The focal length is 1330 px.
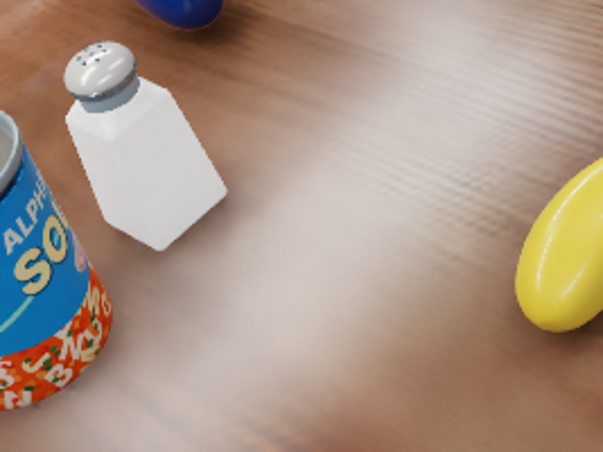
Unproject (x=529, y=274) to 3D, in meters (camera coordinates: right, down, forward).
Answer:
(0.068, 0.014, 0.398)

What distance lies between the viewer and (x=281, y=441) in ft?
1.350

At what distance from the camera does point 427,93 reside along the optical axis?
518mm

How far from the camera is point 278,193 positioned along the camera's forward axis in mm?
500

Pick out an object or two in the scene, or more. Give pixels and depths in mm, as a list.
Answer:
- white salt shaker (132,166): 474 mm
- yellow banana (577,258): 394 mm

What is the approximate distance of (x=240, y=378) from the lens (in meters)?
0.436

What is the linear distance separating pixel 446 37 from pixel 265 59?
0.261ft

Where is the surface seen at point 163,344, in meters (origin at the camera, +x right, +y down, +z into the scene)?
(-0.048, 0.041, 0.459)

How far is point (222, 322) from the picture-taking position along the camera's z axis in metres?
0.458

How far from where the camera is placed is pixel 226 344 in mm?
450

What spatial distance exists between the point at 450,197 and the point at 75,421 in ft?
0.496

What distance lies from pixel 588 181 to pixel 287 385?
11.4 cm

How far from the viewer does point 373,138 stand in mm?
507

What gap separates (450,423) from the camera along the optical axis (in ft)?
1.304
